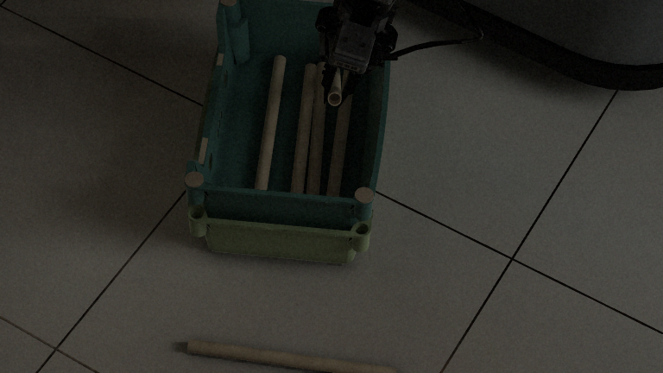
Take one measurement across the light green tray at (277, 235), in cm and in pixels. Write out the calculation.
Real size ≈ 21.7 cm
Edge pixels: (189, 230), (369, 237)
Size in the image = √((369 - 189)² + (237 - 230)²) = 180 px
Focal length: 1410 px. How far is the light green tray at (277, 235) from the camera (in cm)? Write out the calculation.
Distance from the camera = focal length × real size / size in the image = 1410 × 21.7 / 180 = 170.0 cm
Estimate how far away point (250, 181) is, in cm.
175.7
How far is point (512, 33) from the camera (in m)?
1.885
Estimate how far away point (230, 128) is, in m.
1.807
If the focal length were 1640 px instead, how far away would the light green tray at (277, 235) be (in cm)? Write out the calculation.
Distance from the camera = focal length × real size / size in the image = 1640 × 21.7 / 180 = 197.7 cm
